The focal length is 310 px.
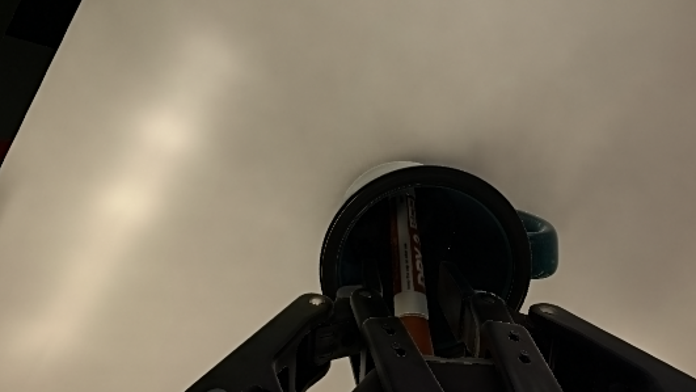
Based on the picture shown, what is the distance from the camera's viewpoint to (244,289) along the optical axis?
25.6 cm

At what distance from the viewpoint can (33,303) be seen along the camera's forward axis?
262mm

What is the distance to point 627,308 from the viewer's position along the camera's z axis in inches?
9.94

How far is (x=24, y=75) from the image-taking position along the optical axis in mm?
1046

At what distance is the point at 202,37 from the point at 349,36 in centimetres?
10.4

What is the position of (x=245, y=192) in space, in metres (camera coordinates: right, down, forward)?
(-0.078, -0.003, 0.242)

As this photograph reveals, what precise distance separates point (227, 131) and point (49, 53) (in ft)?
4.132

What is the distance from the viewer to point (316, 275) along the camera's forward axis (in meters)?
0.253

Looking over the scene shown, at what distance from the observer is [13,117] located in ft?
3.516

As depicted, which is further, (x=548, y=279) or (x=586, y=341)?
(x=548, y=279)

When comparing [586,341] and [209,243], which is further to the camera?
[209,243]

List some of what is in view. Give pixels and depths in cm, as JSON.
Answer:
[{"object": "marker", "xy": [404, 199], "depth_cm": 19.8}]

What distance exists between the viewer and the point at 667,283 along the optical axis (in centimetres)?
24.8

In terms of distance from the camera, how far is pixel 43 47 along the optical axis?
1.028 meters

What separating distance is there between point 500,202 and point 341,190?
12.1cm

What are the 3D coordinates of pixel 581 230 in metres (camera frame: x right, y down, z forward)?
(0.182, 0.026, 0.241)

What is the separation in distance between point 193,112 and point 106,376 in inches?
9.19

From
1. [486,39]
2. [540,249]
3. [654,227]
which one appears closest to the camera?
[540,249]
